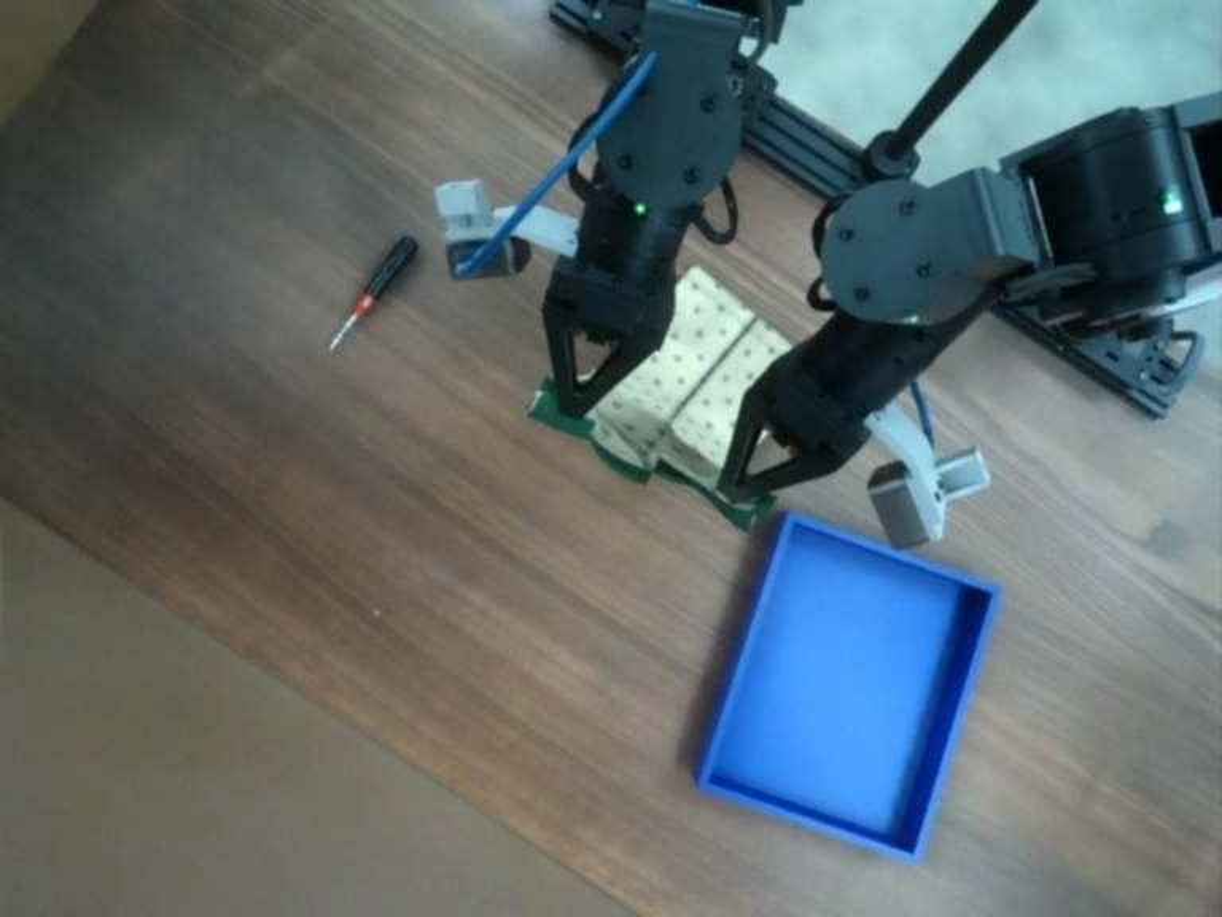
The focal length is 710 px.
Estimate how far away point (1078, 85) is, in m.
1.611
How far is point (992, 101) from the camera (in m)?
1.598
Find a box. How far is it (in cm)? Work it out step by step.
Pixel: (817, 712)
Edges: (732, 647), (960, 724)
Size in the image = √((960 - 732)² + (724 - 647)²) = 241 px
True size ≈ 23.8 cm
Depth = focal length × true size / size in the image = 710 × 23.8 / 241 = 70.1 cm
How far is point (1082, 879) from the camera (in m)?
0.744
